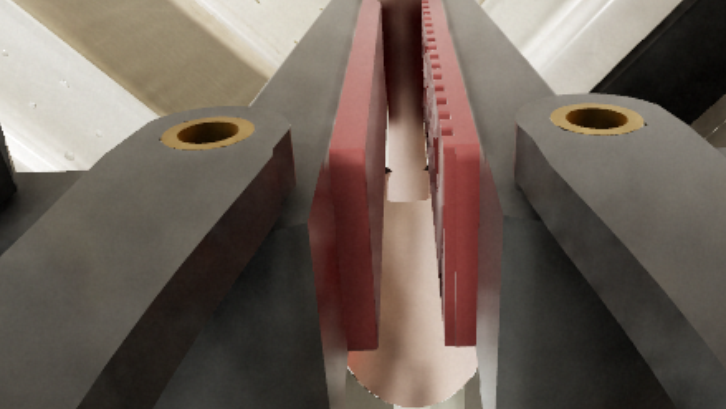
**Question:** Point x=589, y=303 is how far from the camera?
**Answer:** 4.5cm

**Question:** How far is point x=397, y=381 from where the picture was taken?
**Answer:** 15.1cm

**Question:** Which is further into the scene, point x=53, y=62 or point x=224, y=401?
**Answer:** point x=53, y=62

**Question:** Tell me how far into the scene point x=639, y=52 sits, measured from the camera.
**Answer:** 98.2cm

